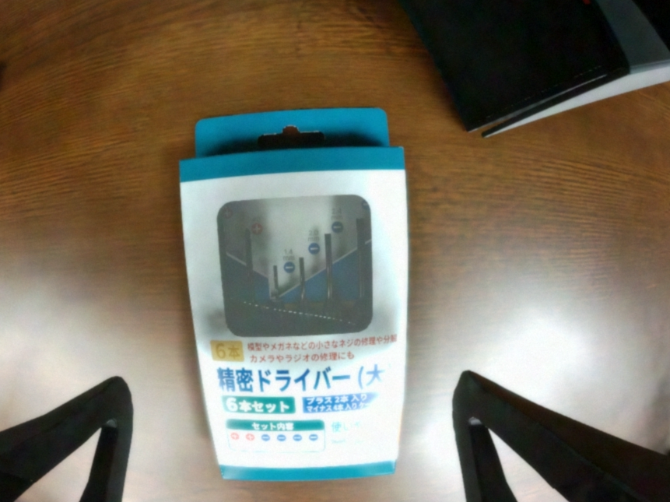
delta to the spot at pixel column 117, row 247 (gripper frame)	3.0 inches to the left / 1.1 inches up / 2.1 inches forward.
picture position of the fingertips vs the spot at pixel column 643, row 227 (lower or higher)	Lower.
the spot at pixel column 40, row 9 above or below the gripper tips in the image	Above.
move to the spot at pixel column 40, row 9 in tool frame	5.6 inches to the left / 6.4 inches up / 3.5 inches forward.
